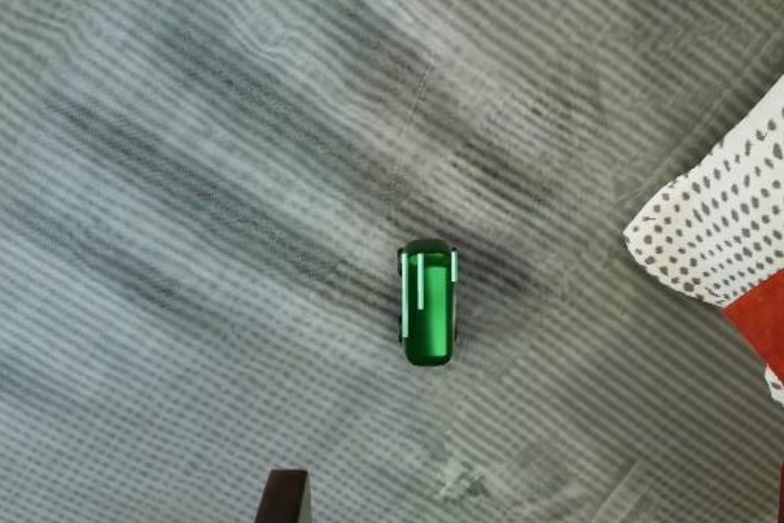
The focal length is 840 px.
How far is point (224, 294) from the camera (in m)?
0.406
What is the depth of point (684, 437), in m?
0.433
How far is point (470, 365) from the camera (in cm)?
42.5
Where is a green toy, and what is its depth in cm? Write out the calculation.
Location: (424, 296)
Edge pixels: (427, 238), (427, 366)
Span in the image = 366 - 238 = 128 px
True span ≈ 5.9 cm
Depth = focal length · true span / span in the image = 840 · 5.9 / 128 = 38.7 cm
